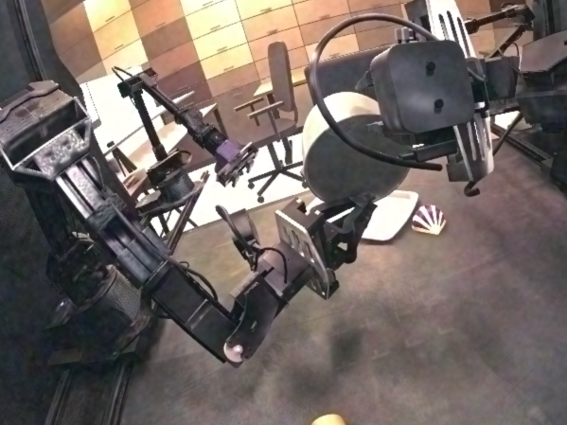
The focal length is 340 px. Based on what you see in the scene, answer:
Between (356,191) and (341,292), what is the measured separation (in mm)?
153

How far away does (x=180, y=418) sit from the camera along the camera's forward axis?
14.80 inches

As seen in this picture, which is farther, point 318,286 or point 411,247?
point 411,247

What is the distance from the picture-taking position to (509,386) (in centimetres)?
25.0

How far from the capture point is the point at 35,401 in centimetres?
47.1

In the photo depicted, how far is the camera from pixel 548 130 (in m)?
0.168

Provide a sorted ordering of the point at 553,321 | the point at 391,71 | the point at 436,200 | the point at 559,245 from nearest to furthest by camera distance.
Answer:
1. the point at 391,71
2. the point at 553,321
3. the point at 559,245
4. the point at 436,200

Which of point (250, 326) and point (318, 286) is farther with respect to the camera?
point (318, 286)

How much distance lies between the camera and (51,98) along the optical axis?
0.288 metres

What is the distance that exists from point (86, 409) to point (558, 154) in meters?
0.978

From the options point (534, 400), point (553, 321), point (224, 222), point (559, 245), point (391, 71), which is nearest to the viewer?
point (391, 71)

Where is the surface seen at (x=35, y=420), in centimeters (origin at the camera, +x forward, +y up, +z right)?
(43.8, -36.8, -50.6)

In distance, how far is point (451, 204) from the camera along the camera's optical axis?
1.777ft

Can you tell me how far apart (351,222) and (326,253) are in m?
0.042

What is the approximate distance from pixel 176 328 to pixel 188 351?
68 mm

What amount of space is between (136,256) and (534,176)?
26.21 inches

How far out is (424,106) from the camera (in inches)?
5.91

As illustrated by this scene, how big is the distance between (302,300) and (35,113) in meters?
0.422

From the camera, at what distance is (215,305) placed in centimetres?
30.2

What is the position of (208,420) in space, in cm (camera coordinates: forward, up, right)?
(36.1, -25.4, -10.8)

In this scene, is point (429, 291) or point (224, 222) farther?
point (224, 222)

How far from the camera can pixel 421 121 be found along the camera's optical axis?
15.2 cm

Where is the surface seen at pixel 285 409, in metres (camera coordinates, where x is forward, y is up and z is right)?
(0.341, -0.224, -0.008)
